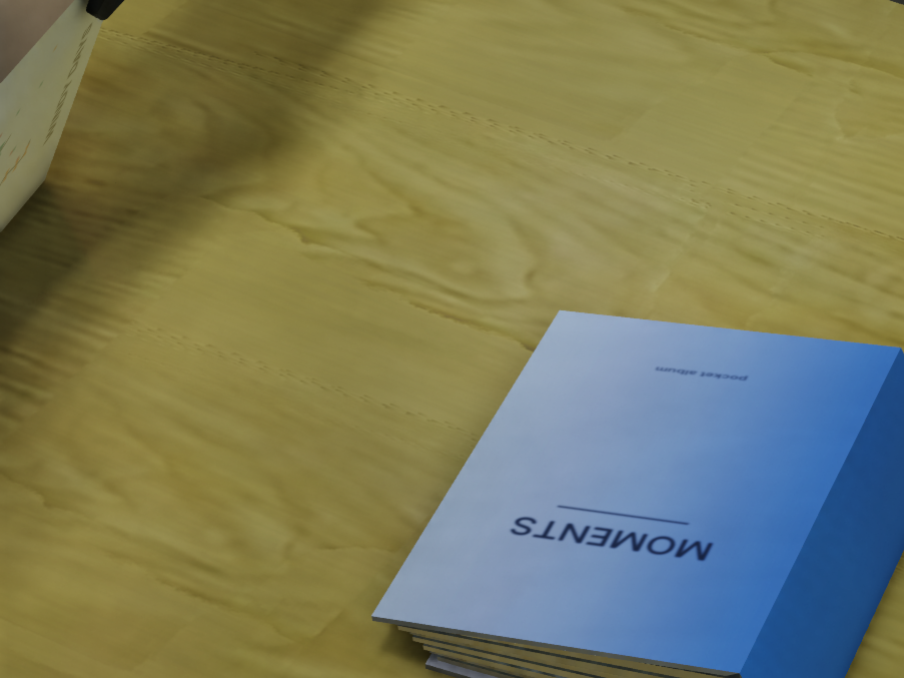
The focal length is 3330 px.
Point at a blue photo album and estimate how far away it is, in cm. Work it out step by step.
Position in the image: (600, 588)
Opposite edges: (487, 426), (876, 607)
Span in pixels = sqrt((876 - 487)^2 + (607 - 426)^2) = 429 px
Physical span: about 13.8 cm
Depth = focal length * physical span / span in pixels = 3330 * 13.8 / 429 = 107.1 cm
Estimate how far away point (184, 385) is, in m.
1.106
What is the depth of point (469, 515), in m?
1.030
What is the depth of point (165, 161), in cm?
119.5
